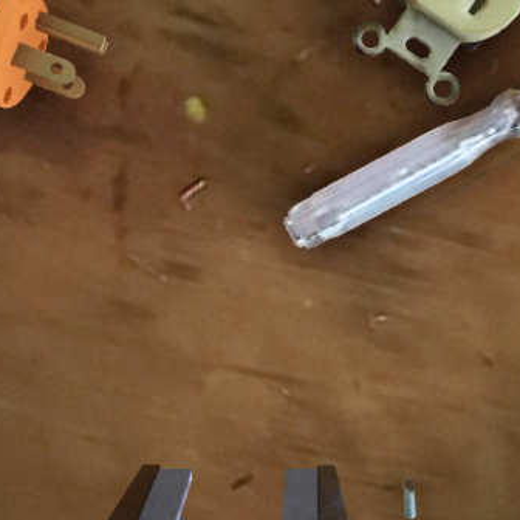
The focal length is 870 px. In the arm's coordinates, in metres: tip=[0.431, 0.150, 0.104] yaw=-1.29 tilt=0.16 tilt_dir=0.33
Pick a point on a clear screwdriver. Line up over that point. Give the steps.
Clear screwdriver: pixel (386, 174)
Spot straight below the gripper: (254, 456)
Gap right in the image ≈ 0.037 m
Gap up in the image ≈ 0.082 m
Image right, in the arm's axes = (cos(yaw), sin(yaw)) = (cos(-1.29), sin(-1.29)) = (0.277, -0.961)
Image up, in the arm's axes = (-sin(yaw), cos(yaw)) = (0.961, 0.277)
Move = gap right × image right + gap up × image up = 0.037 × (0.277, -0.961) + 0.082 × (0.961, 0.277) = (0.089, -0.013) m
Target = tip + move = (0.431, 0.150) + (0.089, -0.013) = (0.520, 0.137) m
Length of the move = √(0.089² + (-0.013)²) = 0.090 m
Already lined up (within 0.02 m)? 0.090 ≥ 0.02, so no
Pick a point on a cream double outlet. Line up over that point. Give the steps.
Cream double outlet: pixel (431, 16)
Spot straight below the gripper: (254, 456)
Gap right in the image ≈ 0.049 m
Gap up in the image ≈ 0.124 m
Image right, in the arm's axes = (cos(yaw), sin(yaw)) = (cos(-1.29), sin(-1.29)) = (0.277, -0.961)
Image up, in the arm's axes = (-sin(yaw), cos(yaw)) = (0.961, 0.277)
Move = gap right × image right + gap up × image up = 0.049 × (0.277, -0.961) + 0.124 × (0.961, 0.277) = (0.133, -0.013) m
Target = tip + move = (0.431, 0.150) + (0.133, -0.013) = (0.564, 0.137) m
Length of the move = √(0.133² + (-0.013)²) = 0.134 m
Already lined up (within 0.02 m)? 0.134 ≥ 0.02, so no
